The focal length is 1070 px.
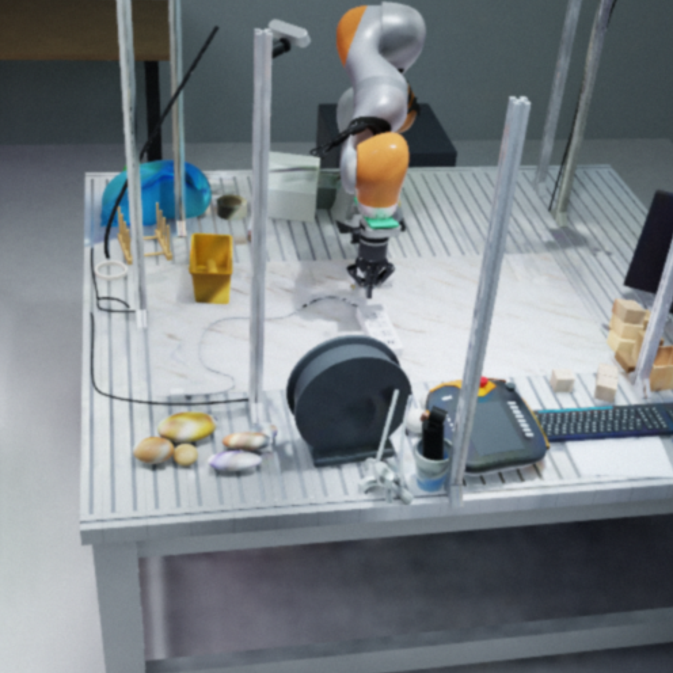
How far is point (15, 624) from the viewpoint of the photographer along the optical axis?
2898 mm

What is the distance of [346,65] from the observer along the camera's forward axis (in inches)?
107.61

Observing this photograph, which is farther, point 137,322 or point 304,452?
point 137,322

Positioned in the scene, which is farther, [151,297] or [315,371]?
[151,297]

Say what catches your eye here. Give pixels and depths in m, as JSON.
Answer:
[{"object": "black keyboard", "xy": [556, 429], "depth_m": 2.513}, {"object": "yellow bin", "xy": [210, 253], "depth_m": 3.035}]

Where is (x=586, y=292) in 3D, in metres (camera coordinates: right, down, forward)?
(0.721, -0.126, 3.087)

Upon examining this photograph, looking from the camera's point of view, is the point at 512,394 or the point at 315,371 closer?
the point at 315,371

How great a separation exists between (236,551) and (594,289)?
51.39 inches

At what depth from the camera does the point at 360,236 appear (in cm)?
261.6

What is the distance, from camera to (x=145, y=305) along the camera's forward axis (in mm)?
2794

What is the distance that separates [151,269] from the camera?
3033 millimetres

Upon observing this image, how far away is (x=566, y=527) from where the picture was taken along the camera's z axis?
3.350 metres

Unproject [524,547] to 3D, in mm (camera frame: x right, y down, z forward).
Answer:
(580, 650, 3263)

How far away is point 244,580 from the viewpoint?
10.116 ft

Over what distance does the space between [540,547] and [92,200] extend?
5.744ft

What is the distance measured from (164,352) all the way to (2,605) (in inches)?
35.30

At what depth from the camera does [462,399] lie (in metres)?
2.189

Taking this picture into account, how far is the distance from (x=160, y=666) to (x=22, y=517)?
2.938 feet
